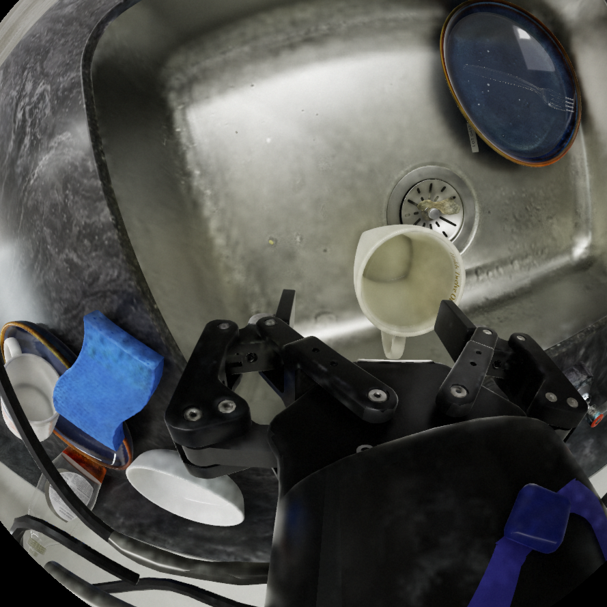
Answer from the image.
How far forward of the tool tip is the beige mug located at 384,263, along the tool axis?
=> 4.9 centimetres
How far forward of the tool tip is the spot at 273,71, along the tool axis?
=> 14.9 centimetres
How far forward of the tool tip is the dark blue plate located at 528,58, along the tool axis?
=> 12.9 centimetres
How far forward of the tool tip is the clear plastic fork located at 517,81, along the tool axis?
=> 12.2 centimetres
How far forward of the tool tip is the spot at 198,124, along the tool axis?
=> 14.6 centimetres
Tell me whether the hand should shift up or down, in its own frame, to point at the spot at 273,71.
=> up
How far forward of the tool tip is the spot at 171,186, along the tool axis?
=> 10.2 centimetres
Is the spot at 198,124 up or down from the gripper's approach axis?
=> up
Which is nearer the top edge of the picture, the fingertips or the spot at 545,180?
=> the spot at 545,180
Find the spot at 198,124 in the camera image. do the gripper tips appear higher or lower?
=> lower
